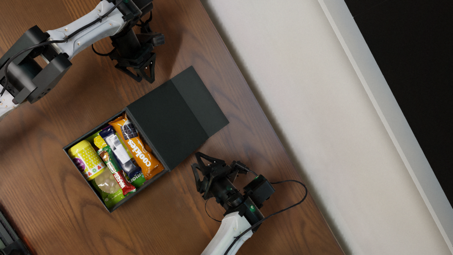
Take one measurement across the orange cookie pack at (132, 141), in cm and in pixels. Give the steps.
True size ≈ 17.5 cm
Endpoints: (117, 118), (155, 174)
Apparent size = √((155 − 117)² + (174 − 118)²) = 68 px
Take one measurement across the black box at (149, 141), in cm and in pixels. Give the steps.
True size ≈ 20.1 cm
Endpoints: (126, 106), (170, 171)
Apparent size = √((170 − 126)² + (171 − 106)²) = 78 px
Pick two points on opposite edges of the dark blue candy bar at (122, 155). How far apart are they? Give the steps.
True size ≈ 14.2 cm
Endpoints: (105, 129), (136, 175)
Apparent size = √((136 − 105)² + (175 − 129)²) = 55 px
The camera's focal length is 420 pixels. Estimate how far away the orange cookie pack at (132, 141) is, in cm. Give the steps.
Distance from the camera = focal length × true size / apparent size = 420 × 17.5 / 68 = 108.1 cm
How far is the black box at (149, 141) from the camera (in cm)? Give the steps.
Distance from the camera = focal length × true size / apparent size = 420 × 20.1 / 78 = 108.2 cm
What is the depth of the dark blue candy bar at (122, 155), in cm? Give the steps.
Distance from the camera = focal length × true size / apparent size = 420 × 14.2 / 55 = 108.4 cm
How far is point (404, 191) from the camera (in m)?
1.038
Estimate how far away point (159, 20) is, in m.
1.200
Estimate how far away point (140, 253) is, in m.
1.133
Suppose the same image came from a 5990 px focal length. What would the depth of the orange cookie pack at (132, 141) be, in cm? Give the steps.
Distance from the camera = focal length × true size / apparent size = 5990 × 17.5 / 68 = 1541.5 cm
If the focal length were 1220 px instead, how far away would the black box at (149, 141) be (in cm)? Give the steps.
Distance from the camera = focal length × true size / apparent size = 1220 × 20.1 / 78 = 314.4 cm
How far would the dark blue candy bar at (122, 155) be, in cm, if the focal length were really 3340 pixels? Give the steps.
Distance from the camera = focal length × true size / apparent size = 3340 × 14.2 / 55 = 862.3 cm
